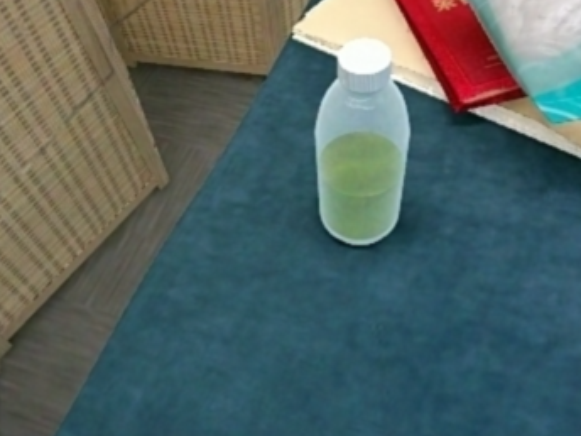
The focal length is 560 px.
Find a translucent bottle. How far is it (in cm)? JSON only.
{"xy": [360, 144], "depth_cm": 33.7}
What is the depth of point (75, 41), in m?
1.015
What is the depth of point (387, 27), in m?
0.554
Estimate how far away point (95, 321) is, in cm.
124.0
